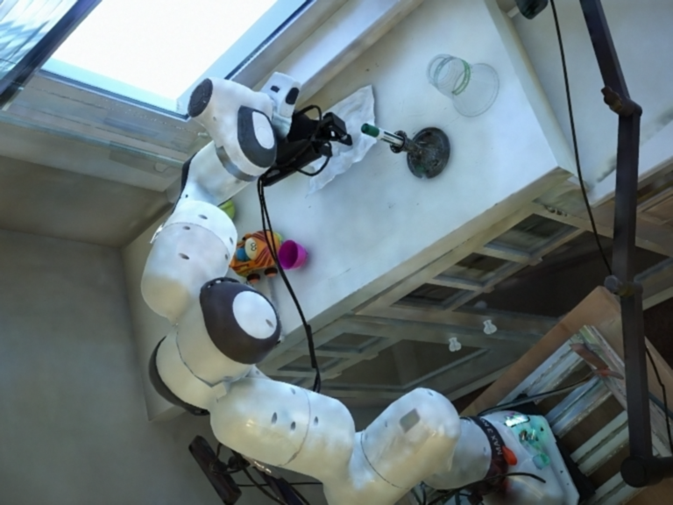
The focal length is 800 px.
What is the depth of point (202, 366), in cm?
102.3
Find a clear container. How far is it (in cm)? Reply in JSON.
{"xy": [472, 95], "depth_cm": 133.5}
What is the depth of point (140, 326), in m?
1.97
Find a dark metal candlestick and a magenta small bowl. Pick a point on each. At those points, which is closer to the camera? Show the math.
Dark metal candlestick: at (420, 160), depth ≈ 141.8 cm
Magenta small bowl: at (290, 252), depth ≈ 162.7 cm
Depths: 141.8 < 162.7
Closer to the camera: dark metal candlestick
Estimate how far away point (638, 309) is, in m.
1.04
